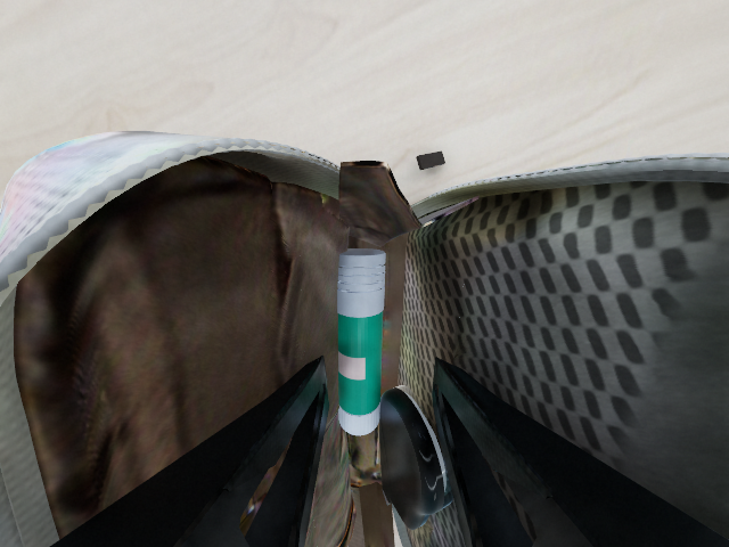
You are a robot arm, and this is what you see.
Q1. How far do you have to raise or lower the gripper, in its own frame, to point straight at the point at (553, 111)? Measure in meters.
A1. The gripper's vertical error to the point at (553, 111), expressed in its own frame, is 0.109 meters up.

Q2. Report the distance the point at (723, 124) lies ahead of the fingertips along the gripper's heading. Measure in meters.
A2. Still 0.048 meters.

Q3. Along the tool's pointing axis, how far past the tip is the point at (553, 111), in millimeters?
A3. 51 millimeters in the pointing direction.

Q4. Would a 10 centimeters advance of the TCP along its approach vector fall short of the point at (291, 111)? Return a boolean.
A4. false

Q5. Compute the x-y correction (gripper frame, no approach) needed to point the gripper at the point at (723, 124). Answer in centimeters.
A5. Shift 16.0 centimeters to the right and 10.2 centimeters up.

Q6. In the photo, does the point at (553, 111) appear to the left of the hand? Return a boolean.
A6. false

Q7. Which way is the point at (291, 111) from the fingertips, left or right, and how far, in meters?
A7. 0.044 meters to the left or so.

